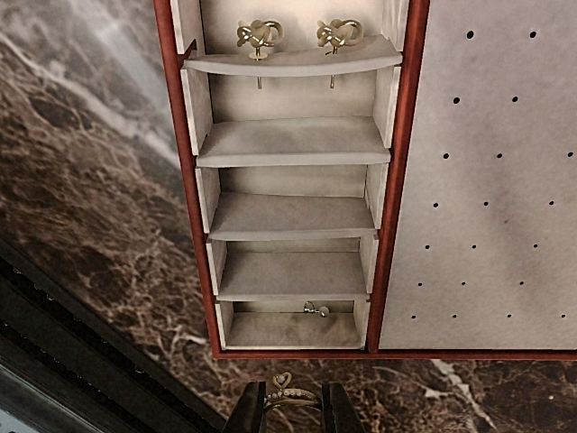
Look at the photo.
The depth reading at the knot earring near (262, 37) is 8.0 cm.
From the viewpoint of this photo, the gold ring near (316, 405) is 8.3 cm away.
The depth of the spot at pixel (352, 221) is 10.4 cm.
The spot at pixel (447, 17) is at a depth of 7.4 cm.
